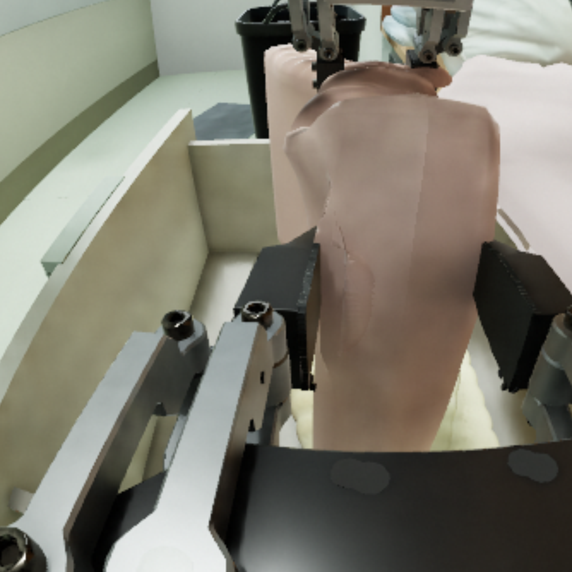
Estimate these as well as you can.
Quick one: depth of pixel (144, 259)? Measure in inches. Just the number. 15.7
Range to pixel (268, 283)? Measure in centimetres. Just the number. 8.2
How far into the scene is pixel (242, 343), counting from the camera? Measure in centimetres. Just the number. 5.2
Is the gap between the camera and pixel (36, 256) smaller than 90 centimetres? No.
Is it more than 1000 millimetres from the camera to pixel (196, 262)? No.
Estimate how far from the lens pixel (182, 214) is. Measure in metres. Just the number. 0.501
